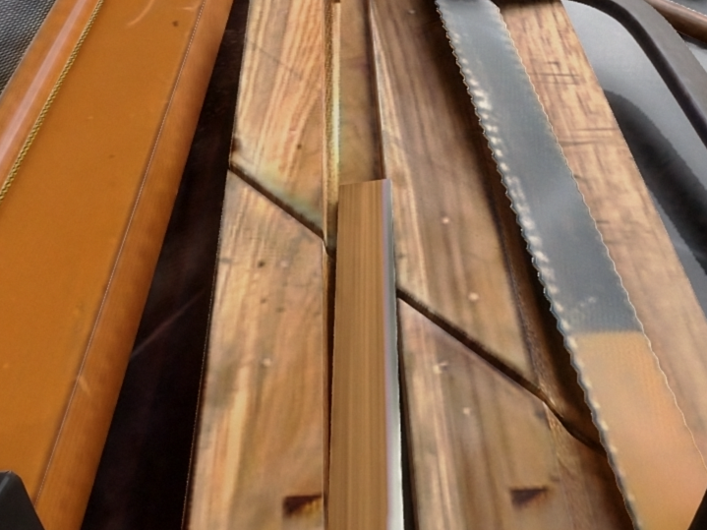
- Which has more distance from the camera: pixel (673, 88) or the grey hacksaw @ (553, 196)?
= pixel (673, 88)
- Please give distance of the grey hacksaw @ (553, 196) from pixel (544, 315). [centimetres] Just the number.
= 4.2
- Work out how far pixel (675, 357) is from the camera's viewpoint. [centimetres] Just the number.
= 20.8
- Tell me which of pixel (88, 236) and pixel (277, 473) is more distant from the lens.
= pixel (88, 236)
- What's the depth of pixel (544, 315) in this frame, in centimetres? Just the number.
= 21.8
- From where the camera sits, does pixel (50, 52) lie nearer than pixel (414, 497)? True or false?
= false
